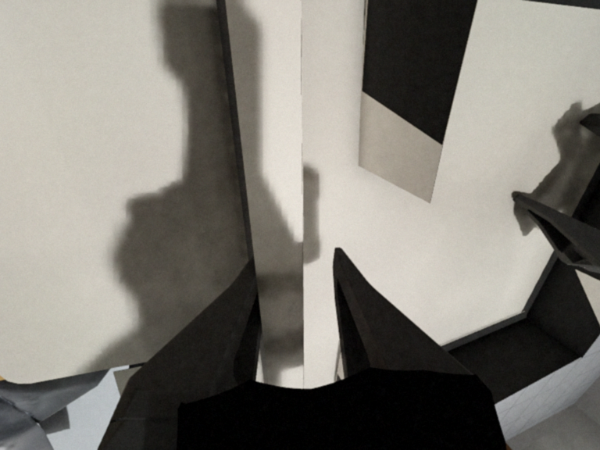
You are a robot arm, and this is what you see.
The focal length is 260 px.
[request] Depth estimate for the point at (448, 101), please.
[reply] roughly 10.0 centimeters
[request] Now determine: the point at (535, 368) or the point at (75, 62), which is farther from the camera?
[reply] the point at (535, 368)
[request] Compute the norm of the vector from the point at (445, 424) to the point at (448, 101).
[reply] roughly 11.4 centimeters
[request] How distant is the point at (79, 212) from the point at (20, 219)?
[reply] roughly 2.2 centimeters
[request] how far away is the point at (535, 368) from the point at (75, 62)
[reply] roughly 49.2 centimeters
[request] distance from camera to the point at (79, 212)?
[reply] roughly 12.5 centimeters
